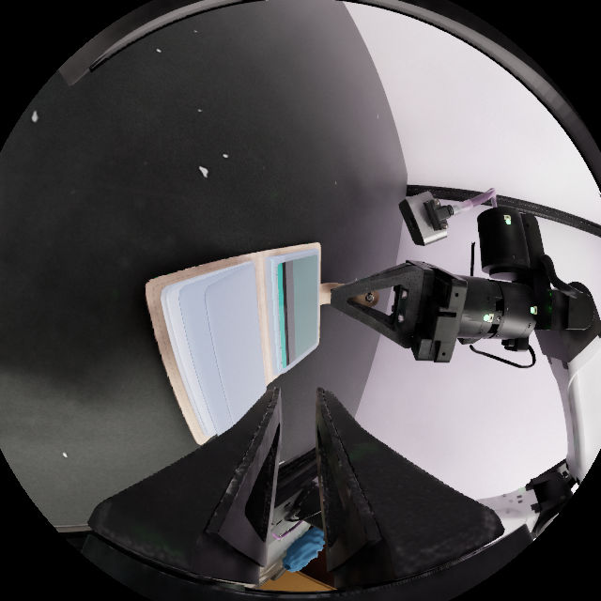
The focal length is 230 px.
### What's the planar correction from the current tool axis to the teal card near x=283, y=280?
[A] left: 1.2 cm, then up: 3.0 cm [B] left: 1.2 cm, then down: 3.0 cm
[A] left: 1.2 cm, then up: 3.0 cm

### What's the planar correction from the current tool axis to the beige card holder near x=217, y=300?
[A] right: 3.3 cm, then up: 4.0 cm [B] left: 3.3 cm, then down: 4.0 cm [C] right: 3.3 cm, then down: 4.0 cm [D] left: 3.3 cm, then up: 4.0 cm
[D] left: 3.3 cm, then up: 4.0 cm

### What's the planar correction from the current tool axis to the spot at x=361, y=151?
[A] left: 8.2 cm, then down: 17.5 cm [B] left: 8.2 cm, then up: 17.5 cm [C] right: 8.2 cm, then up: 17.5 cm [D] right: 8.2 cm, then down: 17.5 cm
[C] right: 8.2 cm, then up: 17.5 cm

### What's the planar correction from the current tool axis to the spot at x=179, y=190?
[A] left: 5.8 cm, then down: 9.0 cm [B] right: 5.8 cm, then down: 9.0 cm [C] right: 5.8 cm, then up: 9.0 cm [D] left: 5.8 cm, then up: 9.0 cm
[D] left: 5.8 cm, then up: 9.0 cm

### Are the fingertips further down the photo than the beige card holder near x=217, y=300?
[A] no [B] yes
[B] yes

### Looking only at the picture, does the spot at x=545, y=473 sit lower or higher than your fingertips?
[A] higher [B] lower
[B] lower

